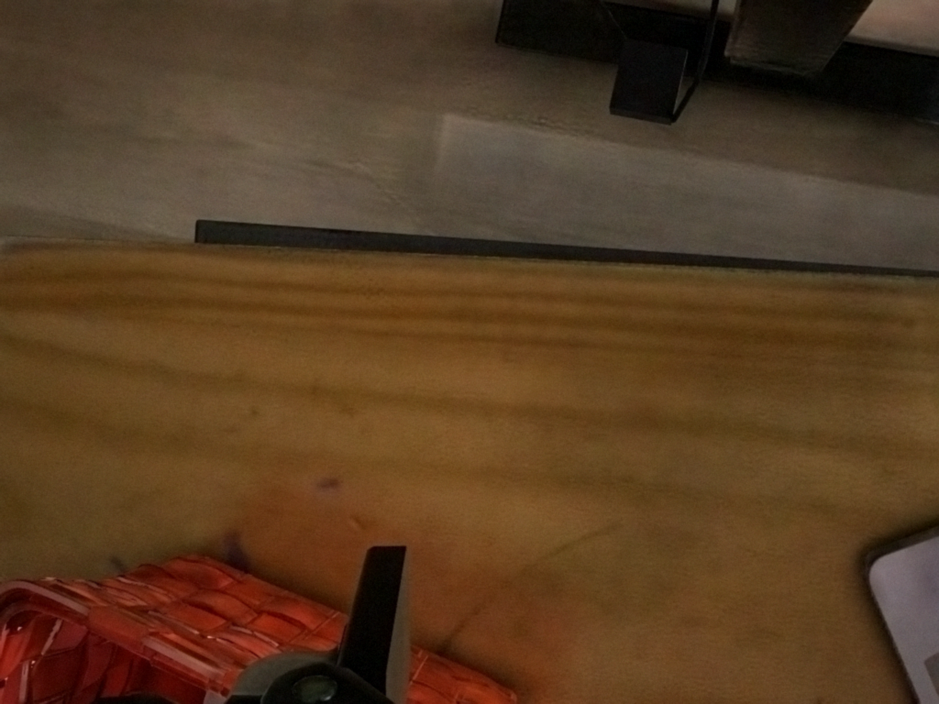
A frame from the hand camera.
### right of the claw: point <380, 411>?
no

### right of the claw: point <908, 640>?
yes

### Please report the distance between the fingertips and point <581, 493>. Measure in metres.
The fingertips are 0.111 meters from point <581, 493>.

### Would moving the gripper 0.05 meters in its pointing direction leave it still before point <380, 411>?
yes

